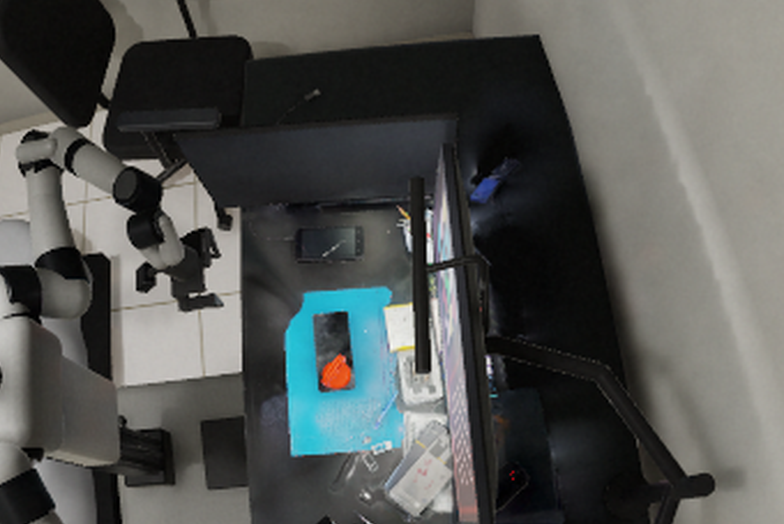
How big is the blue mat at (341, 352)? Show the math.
Real size ≈ 33.3 cm
Endpoints: (337, 291), (349, 452)
Size in pixels = √((349 - 337)² + (452 - 291)²) = 161 px
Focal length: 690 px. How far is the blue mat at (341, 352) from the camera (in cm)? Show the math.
Distance from the camera = focal length × real size / size in pixels = 690 × 33.3 / 161 = 142.7 cm
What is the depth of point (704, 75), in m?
0.935
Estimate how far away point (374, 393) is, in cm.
132.7
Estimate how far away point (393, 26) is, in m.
2.464
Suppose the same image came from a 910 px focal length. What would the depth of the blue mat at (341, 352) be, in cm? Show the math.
Distance from the camera = focal length × real size / size in pixels = 910 × 33.3 / 161 = 188.2 cm
